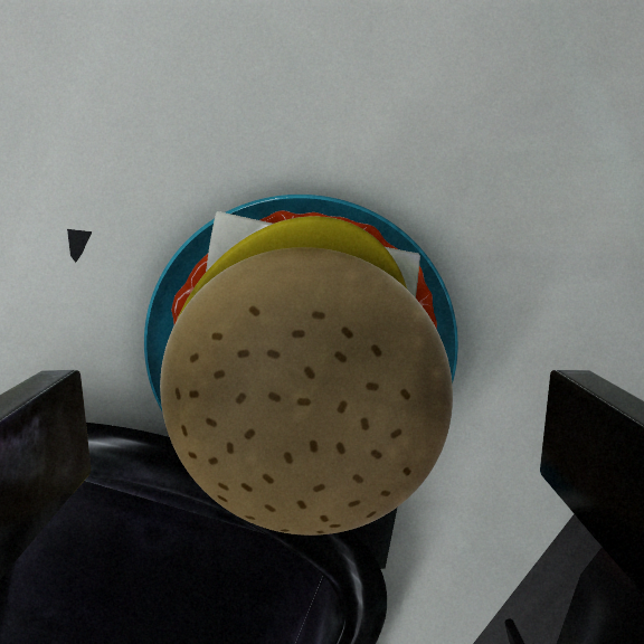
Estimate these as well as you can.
Does reaching the point at <427, 536> mean moving the hand left or right?
Right.
how far left-right is the point at <424, 551> relative to the hand
Report lengths in centimeters.
Looks like 4.1 cm right.
If the jaws kept going straight ahead, would they pass within 5 cm of the point at <116, 377>?
No.
